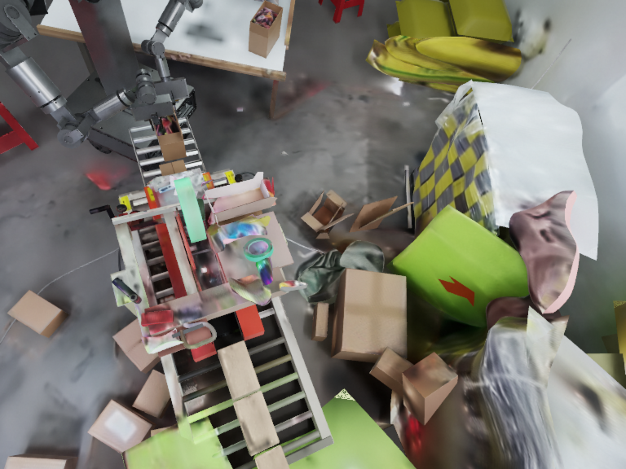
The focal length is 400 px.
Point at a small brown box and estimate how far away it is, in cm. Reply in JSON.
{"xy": [36, 317], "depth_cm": 197.3}
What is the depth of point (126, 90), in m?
1.51
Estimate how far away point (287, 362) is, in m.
1.70
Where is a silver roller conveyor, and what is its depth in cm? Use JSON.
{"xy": [151, 149], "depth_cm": 194.5}
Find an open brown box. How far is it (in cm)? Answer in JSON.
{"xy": [332, 210], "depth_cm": 259.8}
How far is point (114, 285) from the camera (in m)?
1.43
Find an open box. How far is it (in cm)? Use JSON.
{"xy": [242, 186], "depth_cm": 158.2}
